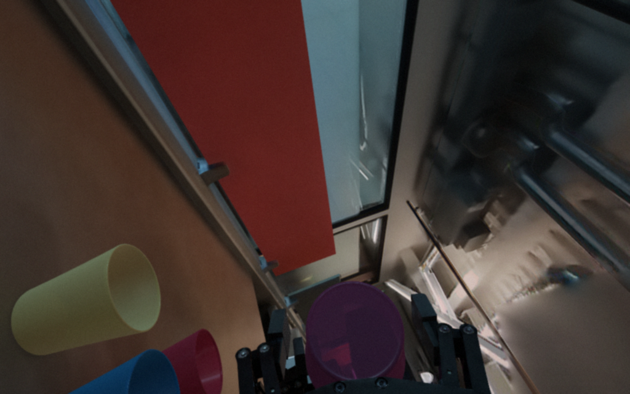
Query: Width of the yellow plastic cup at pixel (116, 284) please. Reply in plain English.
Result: Edge to edge, the yellow plastic cup at pixel (116, 284) spans 2.5 inches.
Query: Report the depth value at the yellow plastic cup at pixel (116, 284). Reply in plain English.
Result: The z-distance from the camera to the yellow plastic cup at pixel (116, 284) is 11.3 inches.
